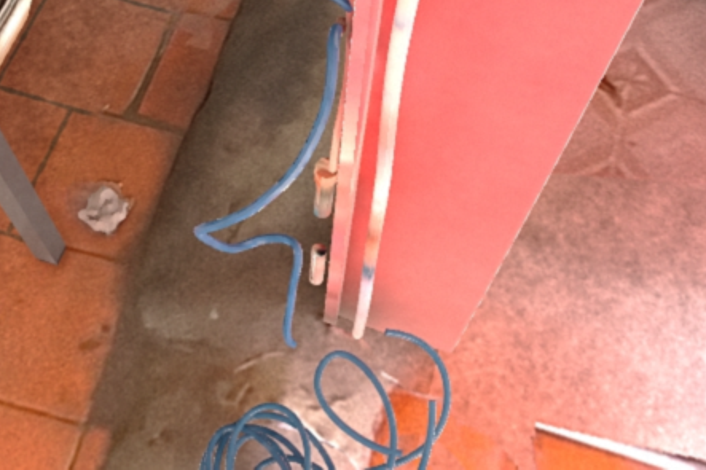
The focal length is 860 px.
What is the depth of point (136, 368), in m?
1.516
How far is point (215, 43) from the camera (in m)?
1.881
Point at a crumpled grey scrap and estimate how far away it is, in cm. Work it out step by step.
Location: (105, 201)
Edge pixels: (91, 226), (116, 196)
Span in pixels = √((116 − 91)² + (226 − 196)²) = 39 px
Real span ≈ 8.0 cm
Depth = focal length × real span / span in pixels = 860 × 8.0 / 39 = 176.4 cm
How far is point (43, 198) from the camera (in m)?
1.687
